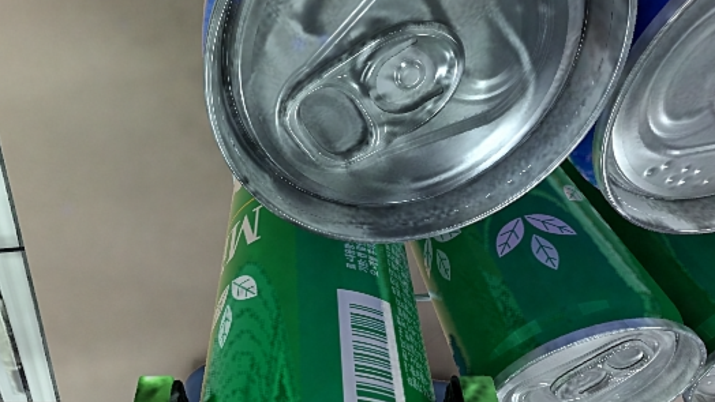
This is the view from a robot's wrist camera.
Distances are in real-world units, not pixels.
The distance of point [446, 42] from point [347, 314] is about 6 centimeters.
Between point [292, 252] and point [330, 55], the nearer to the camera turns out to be point [330, 55].
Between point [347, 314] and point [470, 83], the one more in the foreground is point [470, 83].
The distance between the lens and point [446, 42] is 7 centimeters.
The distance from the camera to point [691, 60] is 8 centimeters.
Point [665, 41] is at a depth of 7 centimeters.
